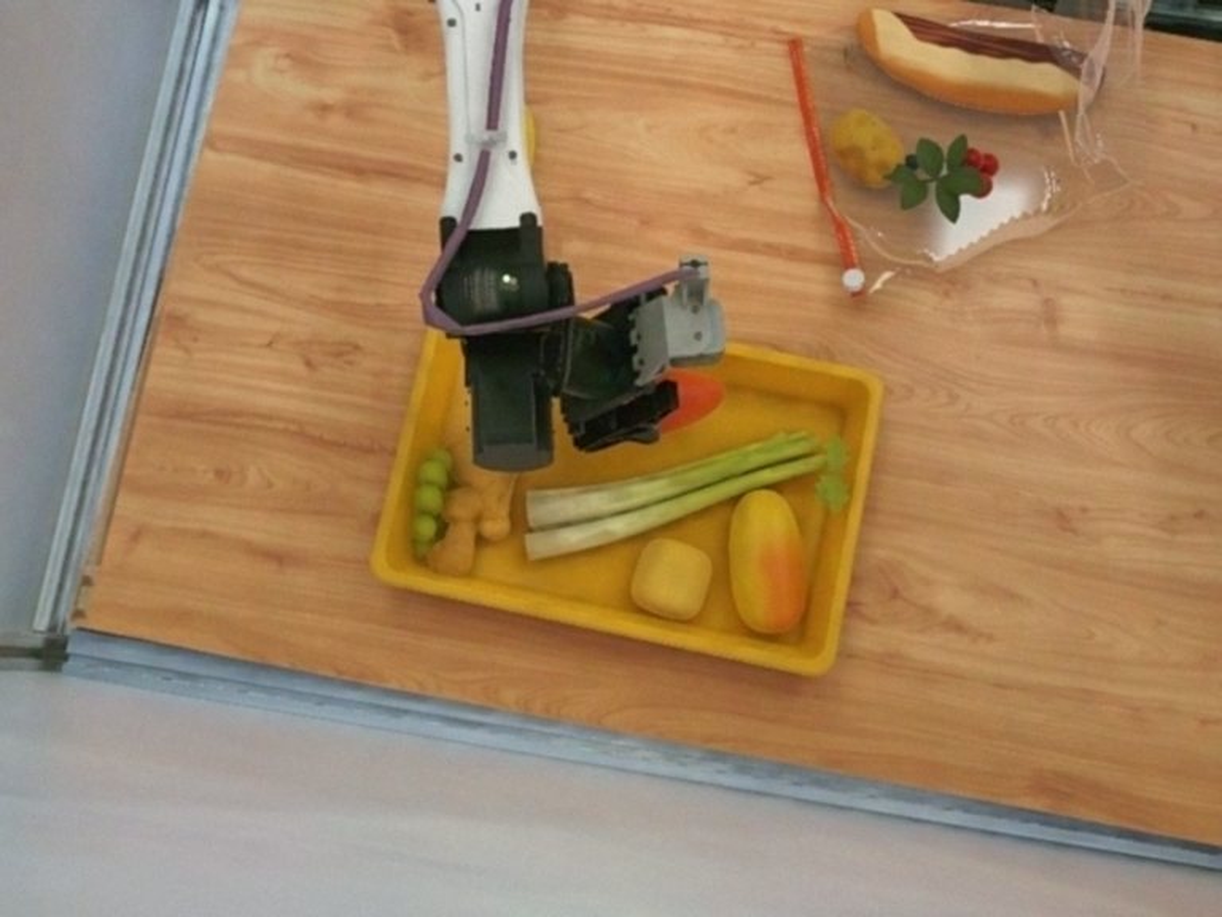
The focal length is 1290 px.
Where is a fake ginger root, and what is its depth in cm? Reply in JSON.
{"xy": [444, 558], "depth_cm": 108.3}
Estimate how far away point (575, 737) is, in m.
1.104
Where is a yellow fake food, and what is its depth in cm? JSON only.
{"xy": [863, 158], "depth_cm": 112.0}
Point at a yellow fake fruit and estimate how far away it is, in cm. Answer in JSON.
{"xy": [659, 569], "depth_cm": 105.3}
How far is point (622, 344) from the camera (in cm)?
95.3
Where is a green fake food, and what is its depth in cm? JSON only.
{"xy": [425, 526], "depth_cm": 107.7}
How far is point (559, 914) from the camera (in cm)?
43.8
